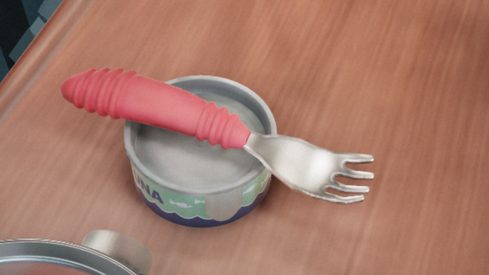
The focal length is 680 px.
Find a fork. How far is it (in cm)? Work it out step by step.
Location: (282, 158)
Edges: (67, 78), (348, 178)
Size in the image = sqrt((348 - 67)^2 + (178 - 78)^2) = 298 px
True size: about 12.5 cm
Depth = focal length * true size / size in the image = 680 * 12.5 / 298 = 28.5 cm
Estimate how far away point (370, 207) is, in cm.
32.0
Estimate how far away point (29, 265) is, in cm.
19.8
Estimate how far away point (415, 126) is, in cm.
34.9
